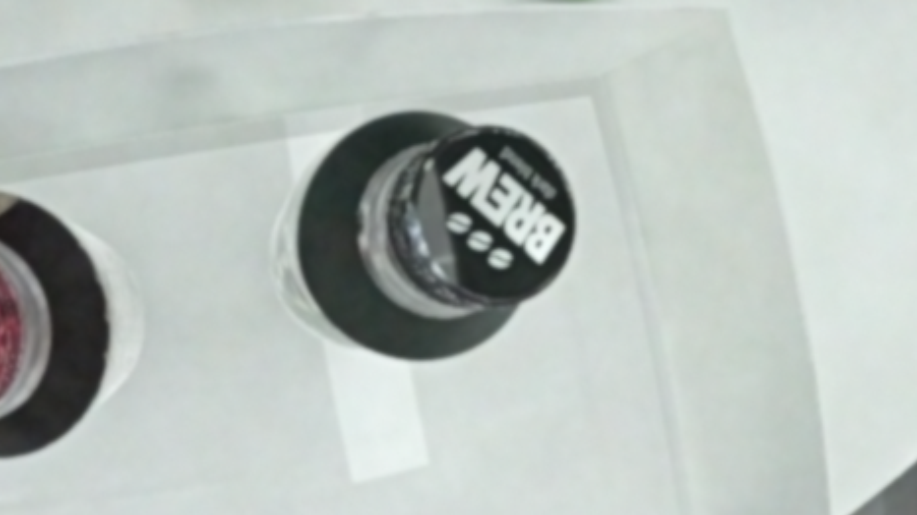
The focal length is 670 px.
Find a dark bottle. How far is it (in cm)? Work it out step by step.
Pixel: (378, 301)
Edge pixels: (354, 130), (415, 361)
Span in pixels = √((415 - 354)² + (361 - 130)²) = 239 px
Actual span ≈ 5.9 cm
Distance from the camera = focal length × actual span / span in pixels = 670 × 5.9 / 239 = 16.5 cm
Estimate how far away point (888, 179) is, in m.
0.381
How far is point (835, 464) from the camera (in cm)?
32.2
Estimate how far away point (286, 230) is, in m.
0.181
